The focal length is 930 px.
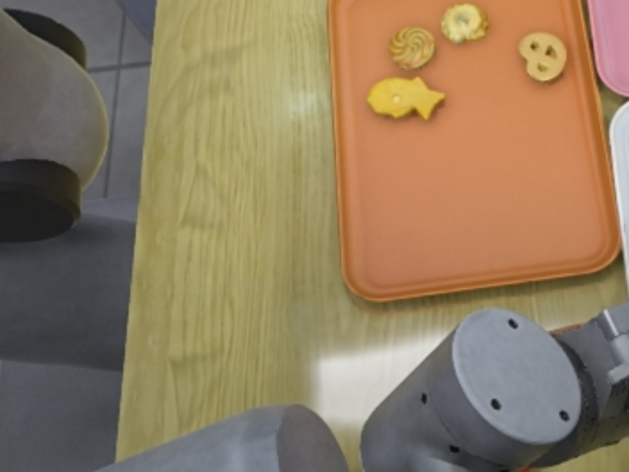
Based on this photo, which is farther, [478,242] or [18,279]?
[18,279]

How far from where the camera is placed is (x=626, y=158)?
701 millimetres

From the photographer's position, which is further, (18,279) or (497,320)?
(18,279)

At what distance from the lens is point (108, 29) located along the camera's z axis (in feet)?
6.12

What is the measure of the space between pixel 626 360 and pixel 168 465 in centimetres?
19.0

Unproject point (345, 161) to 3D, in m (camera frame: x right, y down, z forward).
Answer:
(0.026, -0.060, 0.760)

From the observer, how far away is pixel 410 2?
0.81 metres

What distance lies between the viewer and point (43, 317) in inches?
38.74

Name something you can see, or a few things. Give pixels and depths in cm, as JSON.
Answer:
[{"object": "yellow fish-shaped cookie", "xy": [390, 93], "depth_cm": 76.5}, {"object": "pretzel-shaped cookie", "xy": [545, 49], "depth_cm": 74.8}, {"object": "yellow flower-edged cookie", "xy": [458, 18], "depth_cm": 77.9}, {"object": "orange tray", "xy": [488, 199], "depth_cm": 72.2}]

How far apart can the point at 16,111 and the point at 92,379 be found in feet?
2.23

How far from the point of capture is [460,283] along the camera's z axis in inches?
27.40

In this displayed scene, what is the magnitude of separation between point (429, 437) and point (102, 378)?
0.99 meters

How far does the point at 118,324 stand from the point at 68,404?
0.30 metres

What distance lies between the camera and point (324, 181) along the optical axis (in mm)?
771

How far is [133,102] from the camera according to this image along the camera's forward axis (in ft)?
5.86

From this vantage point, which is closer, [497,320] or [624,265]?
[497,320]

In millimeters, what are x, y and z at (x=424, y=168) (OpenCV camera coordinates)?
(88, -54, 747)

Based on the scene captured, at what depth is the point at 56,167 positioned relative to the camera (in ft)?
2.31
